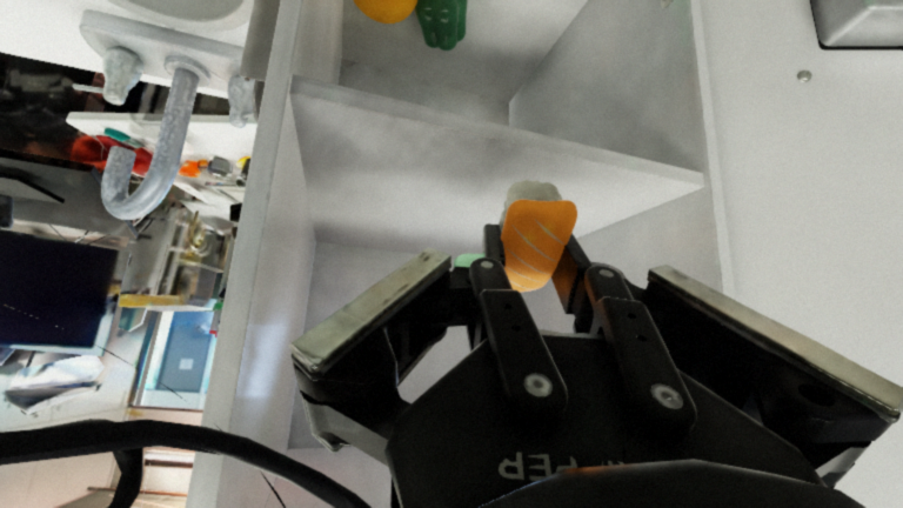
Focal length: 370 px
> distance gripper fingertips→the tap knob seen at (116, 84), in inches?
15.4 in
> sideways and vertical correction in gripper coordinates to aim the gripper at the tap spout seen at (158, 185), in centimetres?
29.9 cm left and 1.9 cm down
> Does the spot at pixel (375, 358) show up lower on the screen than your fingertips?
yes
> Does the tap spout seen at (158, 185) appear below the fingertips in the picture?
no
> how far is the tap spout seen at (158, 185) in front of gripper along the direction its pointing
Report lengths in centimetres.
14.7 cm
